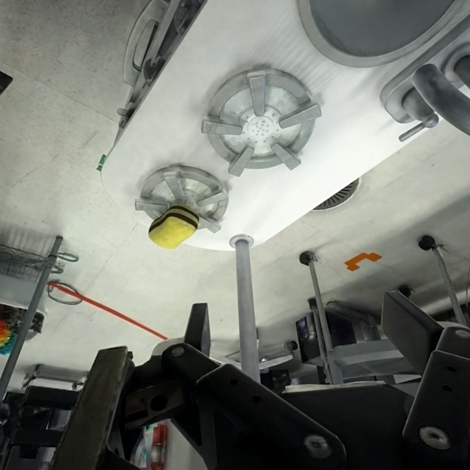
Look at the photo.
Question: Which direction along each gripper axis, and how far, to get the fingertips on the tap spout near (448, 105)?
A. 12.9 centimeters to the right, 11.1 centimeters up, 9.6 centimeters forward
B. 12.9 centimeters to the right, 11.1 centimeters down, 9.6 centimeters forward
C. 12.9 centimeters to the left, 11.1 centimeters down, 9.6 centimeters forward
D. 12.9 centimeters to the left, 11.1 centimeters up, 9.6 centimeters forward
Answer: A

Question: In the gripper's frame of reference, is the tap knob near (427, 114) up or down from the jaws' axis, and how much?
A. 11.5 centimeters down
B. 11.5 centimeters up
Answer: B

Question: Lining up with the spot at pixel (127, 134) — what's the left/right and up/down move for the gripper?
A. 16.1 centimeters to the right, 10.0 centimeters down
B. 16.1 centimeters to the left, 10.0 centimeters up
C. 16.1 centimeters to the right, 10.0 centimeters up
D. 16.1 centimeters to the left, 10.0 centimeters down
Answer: B

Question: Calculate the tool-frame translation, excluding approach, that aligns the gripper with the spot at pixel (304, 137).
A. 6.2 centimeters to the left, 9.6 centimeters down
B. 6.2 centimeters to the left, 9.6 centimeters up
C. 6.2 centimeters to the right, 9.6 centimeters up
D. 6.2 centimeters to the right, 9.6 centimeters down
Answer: C

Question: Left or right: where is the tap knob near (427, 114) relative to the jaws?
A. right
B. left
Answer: A

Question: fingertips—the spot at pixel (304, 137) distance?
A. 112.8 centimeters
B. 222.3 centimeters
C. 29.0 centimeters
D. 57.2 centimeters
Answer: C

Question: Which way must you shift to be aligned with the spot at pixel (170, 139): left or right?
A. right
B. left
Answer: B

